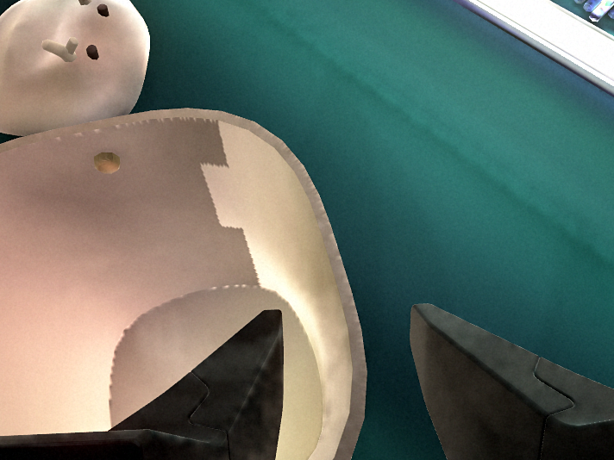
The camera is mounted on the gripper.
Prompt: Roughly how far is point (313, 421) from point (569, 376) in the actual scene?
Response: 175 mm

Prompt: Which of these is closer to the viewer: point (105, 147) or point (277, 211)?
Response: point (105, 147)

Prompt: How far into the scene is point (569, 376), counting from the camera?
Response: 70 mm

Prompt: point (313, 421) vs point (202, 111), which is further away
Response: point (313, 421)

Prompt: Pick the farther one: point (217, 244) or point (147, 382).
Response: point (147, 382)

